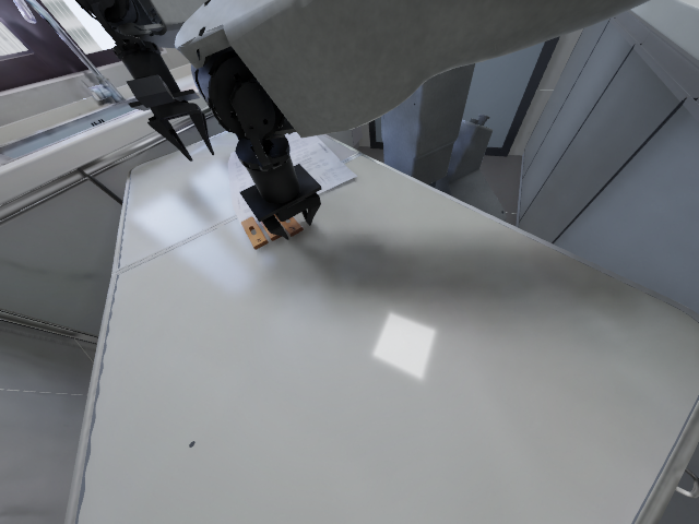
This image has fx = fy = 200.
How much more remote from the camera is pixel 296,139 than pixel 236,12 in centimeters? Round it. Use a full sentence.
The distance from the camera to pixel 296,139 minus the distance to pixel 236,12 comes out to 53 cm.
Depth check: is the slotted wooden bar near 256,239 in front of pixel 223,24 from the camera's point of view?
No.
Which one is more distant from the lens: pixel 152,73 or pixel 356,71? Use a full sentence.
Measured from the camera, the farther of pixel 152,73 and pixel 356,71 is pixel 152,73.
Quick one: depth of pixel 185,2 in centimeters? Round it. Use a full sentence.
Relative to the camera, pixel 185,2 sits at a depth of 35 cm.
Looking at this photo, what's the depth of pixel 273,35 in centimeters? Round it. Use a full sentence.
The camera is separated from pixel 273,35 by 12 cm.
What distance separates pixel 273,35 from the slotted wooden bar near 256,239 in centimeters? Round it. Use a full sentence.
A string stretched from pixel 273,35 to the slotted wooden bar near 256,239 would measure 30 cm.
